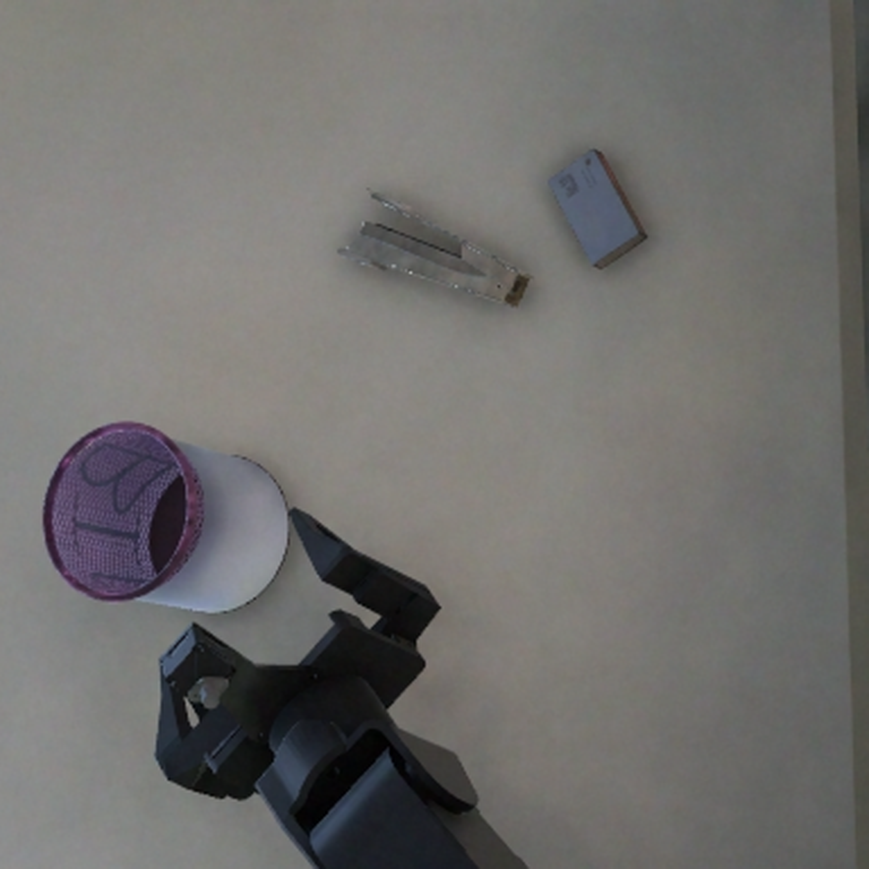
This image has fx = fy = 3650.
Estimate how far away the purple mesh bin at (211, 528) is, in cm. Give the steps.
True size: about 12.8 cm
Edge pixels: (47, 487), (281, 565)
Size in the image = sqrt((281 - 47)^2 + (565 - 487)^2) = 247 px
Depth = focal length * true size / size in the image = 3650 * 12.8 / 247 = 189.1 cm
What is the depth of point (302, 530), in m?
1.796
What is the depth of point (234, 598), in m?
1.871
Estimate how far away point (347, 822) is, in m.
1.698
